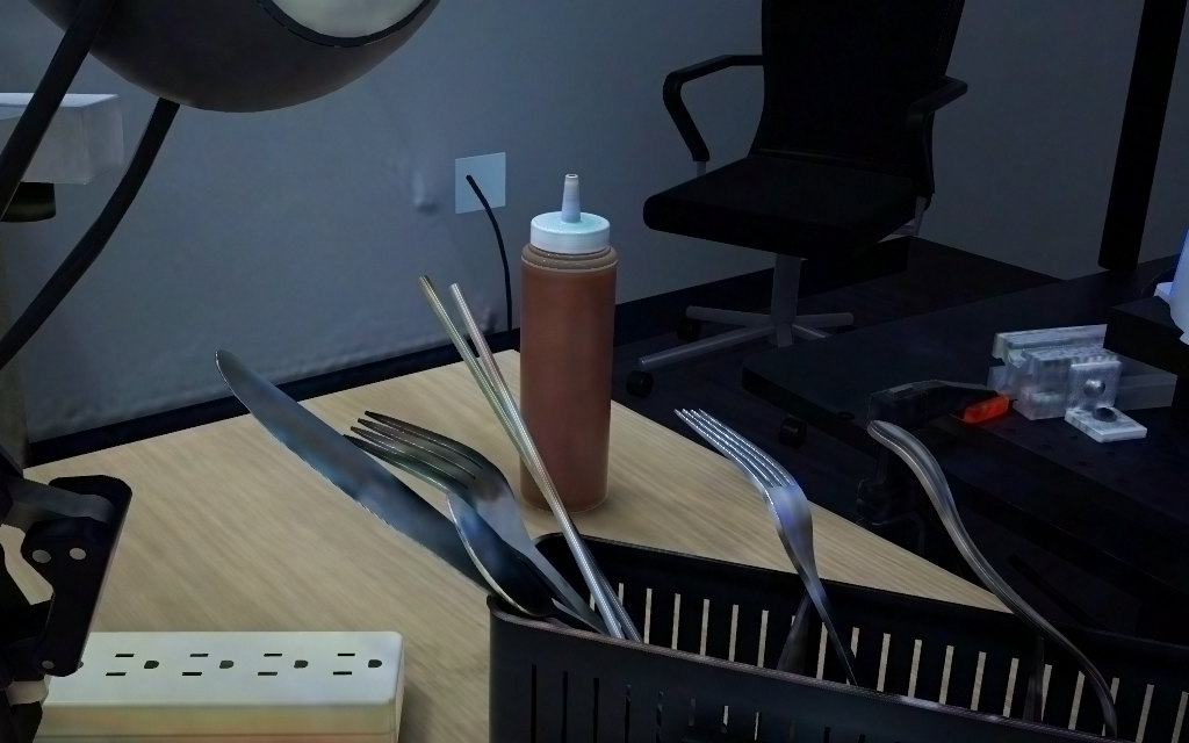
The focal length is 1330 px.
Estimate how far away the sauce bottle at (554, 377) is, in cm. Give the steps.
True size ≈ 4.7 cm
Opposite edges: (520, 377), (611, 379)
Size in the image = √((611 - 520)² + (379 - 377)²) = 91 px
Depth = focal length × true size / size in the image = 1330 × 4.7 / 91 = 68.7 cm
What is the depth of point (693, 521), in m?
0.70
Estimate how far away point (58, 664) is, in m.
0.39
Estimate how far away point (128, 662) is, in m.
0.52
